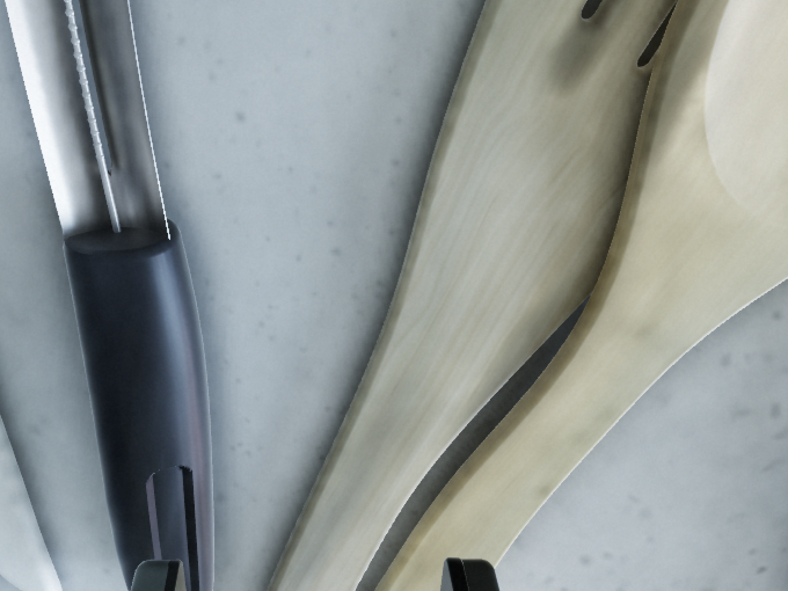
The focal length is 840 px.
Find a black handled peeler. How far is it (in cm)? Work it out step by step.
Position in the image: (129, 282)
Endpoints: (60, 224), (163, 204)
Size in pixels = sqrt((163 - 60)**2 + (224 - 204)**2) = 105 px
Real size ~ 2.1 cm
Distance from the camera = focal length * real size / size in pixels = 840 * 2.1 / 105 = 16.8 cm
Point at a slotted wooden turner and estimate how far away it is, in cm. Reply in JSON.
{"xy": [542, 141], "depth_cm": 16.2}
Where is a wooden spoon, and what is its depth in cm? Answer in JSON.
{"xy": [742, 65], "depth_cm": 14.6}
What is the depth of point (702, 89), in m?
0.147
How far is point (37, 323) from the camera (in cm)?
19.4
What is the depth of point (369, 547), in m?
0.224
